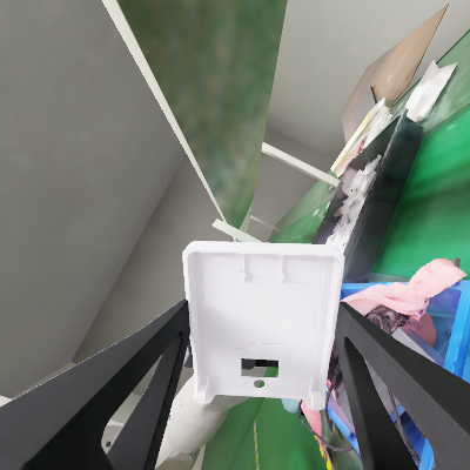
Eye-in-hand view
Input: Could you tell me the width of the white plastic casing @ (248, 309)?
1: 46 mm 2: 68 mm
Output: 2: 68 mm
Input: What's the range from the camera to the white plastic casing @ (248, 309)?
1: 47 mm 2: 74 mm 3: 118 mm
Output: 3: 118 mm
